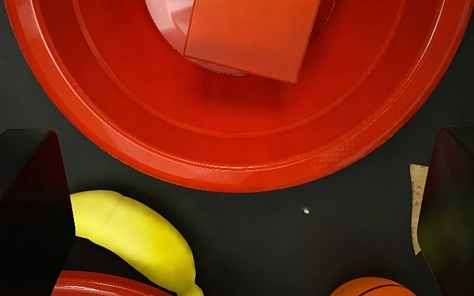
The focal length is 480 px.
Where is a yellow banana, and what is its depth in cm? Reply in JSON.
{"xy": [144, 238], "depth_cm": 24.0}
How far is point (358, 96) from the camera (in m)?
0.197
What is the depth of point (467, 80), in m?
0.234
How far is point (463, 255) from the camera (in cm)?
6.3
